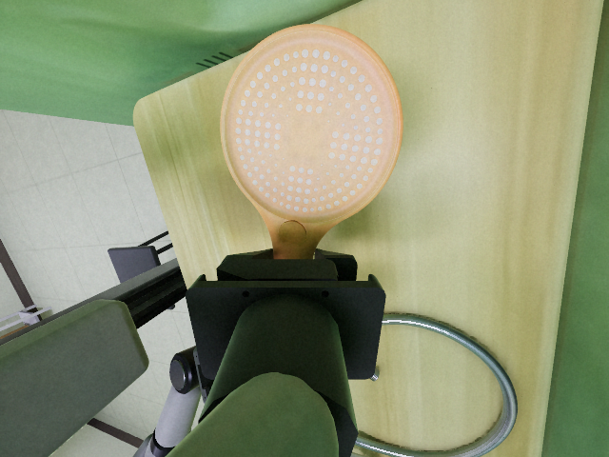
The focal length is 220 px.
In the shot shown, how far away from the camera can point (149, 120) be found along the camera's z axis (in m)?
0.393

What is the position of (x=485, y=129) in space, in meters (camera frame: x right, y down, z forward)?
(0.198, -0.107, 0.240)

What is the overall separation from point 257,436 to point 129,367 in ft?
1.766

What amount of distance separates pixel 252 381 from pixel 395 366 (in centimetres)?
38.2

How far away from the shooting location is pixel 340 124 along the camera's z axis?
0.489 feet

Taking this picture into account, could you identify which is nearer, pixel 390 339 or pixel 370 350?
pixel 370 350

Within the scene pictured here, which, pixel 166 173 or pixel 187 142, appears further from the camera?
pixel 166 173

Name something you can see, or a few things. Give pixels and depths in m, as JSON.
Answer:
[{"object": "silver metal shower hose", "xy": [497, 368], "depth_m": 0.292}]

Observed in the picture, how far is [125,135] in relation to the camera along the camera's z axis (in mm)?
1426

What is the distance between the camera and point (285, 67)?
0.143 metres

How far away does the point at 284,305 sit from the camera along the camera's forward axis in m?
0.103

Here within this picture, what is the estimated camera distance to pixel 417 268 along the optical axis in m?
0.306

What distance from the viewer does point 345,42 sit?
131 mm

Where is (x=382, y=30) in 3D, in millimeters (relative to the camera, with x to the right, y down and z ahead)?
(87, -221, 246)

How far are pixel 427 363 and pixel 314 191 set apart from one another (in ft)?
1.135

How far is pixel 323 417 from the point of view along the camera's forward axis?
63 millimetres

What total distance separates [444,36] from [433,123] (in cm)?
8.3

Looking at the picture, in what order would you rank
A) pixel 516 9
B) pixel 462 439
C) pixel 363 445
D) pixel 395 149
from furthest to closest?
pixel 363 445
pixel 462 439
pixel 516 9
pixel 395 149
